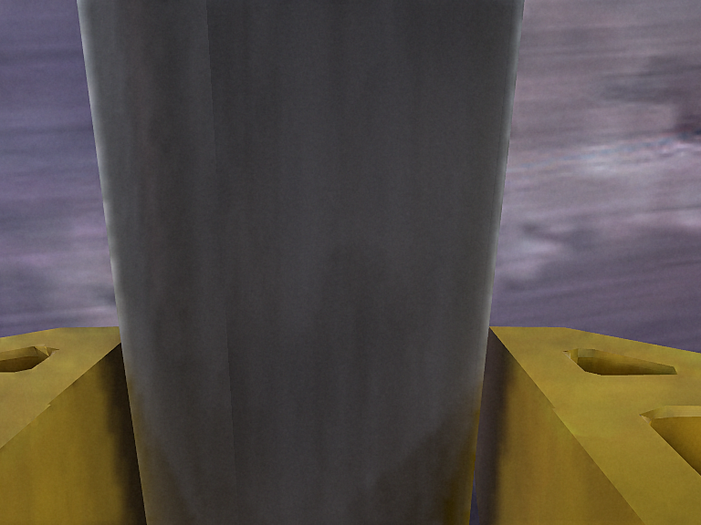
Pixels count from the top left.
The spot at [425, 375] is how far from the camera?
A. 123 mm B. 57 mm
B
distance camera the spot at [628, 293]
A. 113 mm B. 213 mm
B
Give the depth of the spot at [117, 0] relative to the camera.
A. 69 mm B. 47 mm
B
how far the spot at [507, 353] from the spot at [117, 0]
A. 15 mm B. 31 mm
B
Not the pixel distance, the real one: how far is the spot at [597, 508] from the spot at [628, 293]?
A. 175 mm B. 61 mm C. 36 mm D. 103 mm
A
Estimate the distance from the camera to the spot at [432, 112].
A. 139 mm B. 235 mm C. 48 mm D. 82 mm
C
What distance separates the spot at [507, 353] from the camera?
A. 243 mm B. 64 mm C. 125 mm
B
please estimate depth for the spot at [597, 508]
A. 69 mm B. 28 mm C. 109 mm D. 44 mm
D
